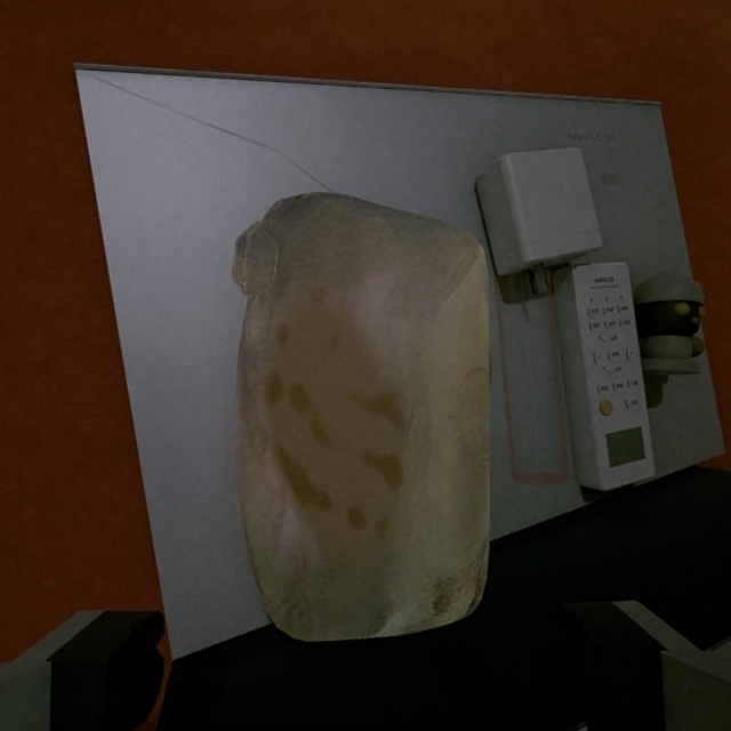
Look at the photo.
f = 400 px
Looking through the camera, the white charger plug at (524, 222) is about 20.2 cm away.
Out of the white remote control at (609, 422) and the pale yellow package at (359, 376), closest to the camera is the pale yellow package.
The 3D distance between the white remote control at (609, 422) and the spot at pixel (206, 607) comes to 22.4 cm.
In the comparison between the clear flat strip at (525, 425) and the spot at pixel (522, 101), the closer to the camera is the clear flat strip at (525, 425).
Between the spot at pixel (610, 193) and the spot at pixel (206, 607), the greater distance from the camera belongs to the spot at pixel (610, 193).
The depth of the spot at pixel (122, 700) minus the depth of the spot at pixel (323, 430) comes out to -5.6 cm.
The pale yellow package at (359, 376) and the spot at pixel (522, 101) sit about 22.3 cm from each other.
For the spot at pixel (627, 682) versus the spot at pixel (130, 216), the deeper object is the spot at pixel (130, 216).
